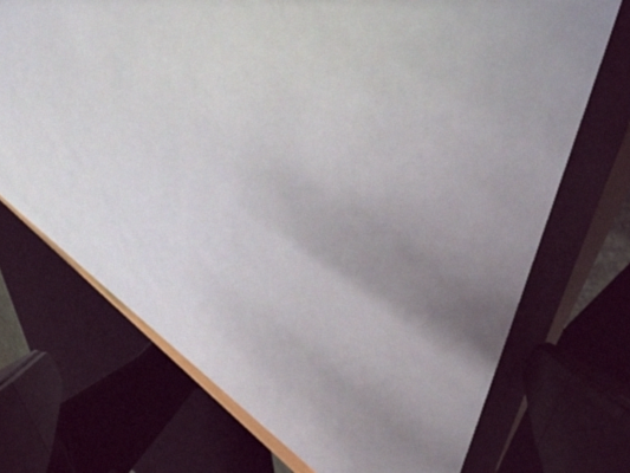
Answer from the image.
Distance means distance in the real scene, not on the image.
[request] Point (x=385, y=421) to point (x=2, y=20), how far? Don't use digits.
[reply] One hundred forty-six millimetres.
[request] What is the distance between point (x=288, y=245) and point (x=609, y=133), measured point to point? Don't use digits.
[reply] Seventy millimetres.
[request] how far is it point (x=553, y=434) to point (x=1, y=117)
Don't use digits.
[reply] One hundred eighty-eight millimetres.
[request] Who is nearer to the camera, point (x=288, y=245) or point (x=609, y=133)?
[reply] Point (x=609, y=133).
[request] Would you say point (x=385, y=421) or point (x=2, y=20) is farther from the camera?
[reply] Point (x=2, y=20).
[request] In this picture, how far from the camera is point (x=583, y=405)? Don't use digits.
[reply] One hundred twenty-two millimetres.
